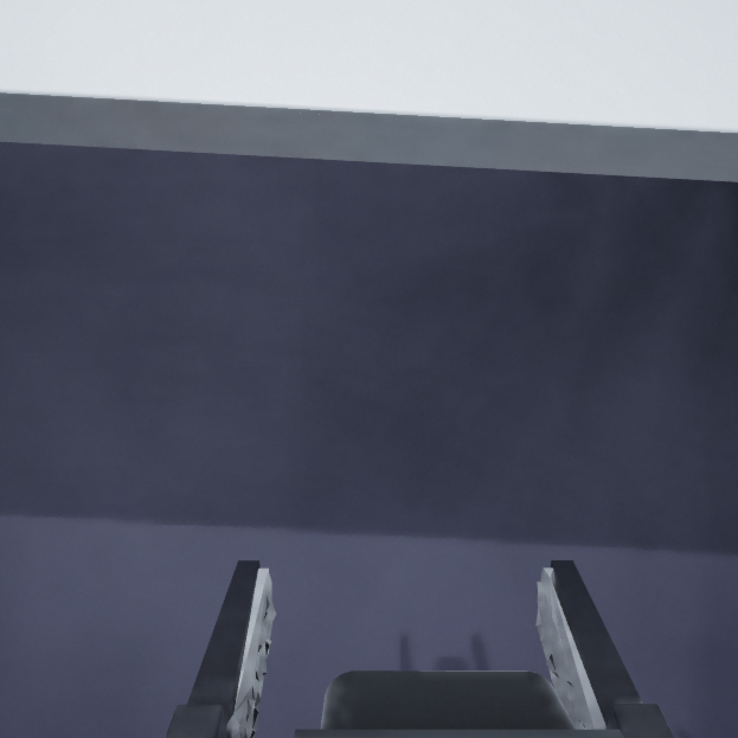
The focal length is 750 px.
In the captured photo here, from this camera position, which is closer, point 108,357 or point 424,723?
point 424,723

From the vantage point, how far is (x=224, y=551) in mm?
870

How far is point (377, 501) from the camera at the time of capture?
0.877 metres

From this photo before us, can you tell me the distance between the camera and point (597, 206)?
91.3 cm

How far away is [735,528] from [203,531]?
0.621 m

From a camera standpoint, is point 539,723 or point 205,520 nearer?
point 539,723

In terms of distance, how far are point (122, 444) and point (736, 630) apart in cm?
74.5

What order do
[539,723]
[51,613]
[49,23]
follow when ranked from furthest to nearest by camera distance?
[51,613]
[49,23]
[539,723]

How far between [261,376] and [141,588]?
0.280 metres

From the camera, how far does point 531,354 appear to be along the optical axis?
2.935ft

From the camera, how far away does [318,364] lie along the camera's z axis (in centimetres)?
89.2

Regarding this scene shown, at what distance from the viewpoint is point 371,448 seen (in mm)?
883

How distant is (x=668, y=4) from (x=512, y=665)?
83.4 cm

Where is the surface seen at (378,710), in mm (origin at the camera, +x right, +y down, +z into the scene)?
(1, 31, 69)

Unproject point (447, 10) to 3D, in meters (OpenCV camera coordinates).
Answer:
(0.015, -0.067, 0.140)

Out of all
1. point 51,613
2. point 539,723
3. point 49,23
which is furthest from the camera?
point 51,613

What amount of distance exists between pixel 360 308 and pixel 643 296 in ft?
1.120

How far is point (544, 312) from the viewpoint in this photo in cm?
90.0

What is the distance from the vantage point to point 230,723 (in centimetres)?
11.8

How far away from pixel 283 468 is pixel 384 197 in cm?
34.9

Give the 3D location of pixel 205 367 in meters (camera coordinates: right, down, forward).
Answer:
(-0.194, -0.001, 0.891)

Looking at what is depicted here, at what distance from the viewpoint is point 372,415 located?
88.7 cm

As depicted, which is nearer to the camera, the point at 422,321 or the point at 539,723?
the point at 539,723
